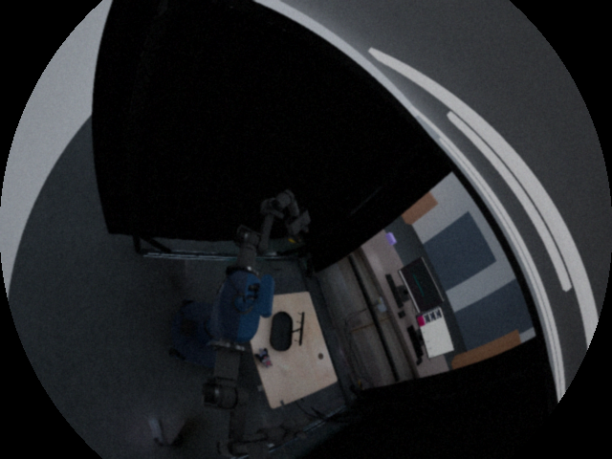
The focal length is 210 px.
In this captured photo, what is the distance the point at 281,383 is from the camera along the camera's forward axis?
1.14m

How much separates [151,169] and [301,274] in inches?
79.97

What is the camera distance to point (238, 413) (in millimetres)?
563

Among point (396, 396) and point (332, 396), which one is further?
point (332, 396)

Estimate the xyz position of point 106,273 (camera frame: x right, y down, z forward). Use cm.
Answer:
(-179.1, 40.0, 126.6)

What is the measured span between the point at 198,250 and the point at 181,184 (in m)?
0.88

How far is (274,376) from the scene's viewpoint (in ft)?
3.77

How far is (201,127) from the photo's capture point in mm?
1078

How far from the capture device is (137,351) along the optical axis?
111.9cm

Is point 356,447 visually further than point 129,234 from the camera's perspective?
No

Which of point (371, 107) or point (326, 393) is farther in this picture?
point (326, 393)

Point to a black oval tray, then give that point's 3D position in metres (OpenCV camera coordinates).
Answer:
(278, 343), at (-0.189, 0.792, 1.310)

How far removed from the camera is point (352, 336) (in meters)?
2.48

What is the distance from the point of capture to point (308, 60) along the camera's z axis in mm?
904

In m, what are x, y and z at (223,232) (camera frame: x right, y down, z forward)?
(-0.862, 0.035, 2.087)

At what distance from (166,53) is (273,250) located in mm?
2301

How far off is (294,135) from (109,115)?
1.24 meters

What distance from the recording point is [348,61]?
31.02 inches
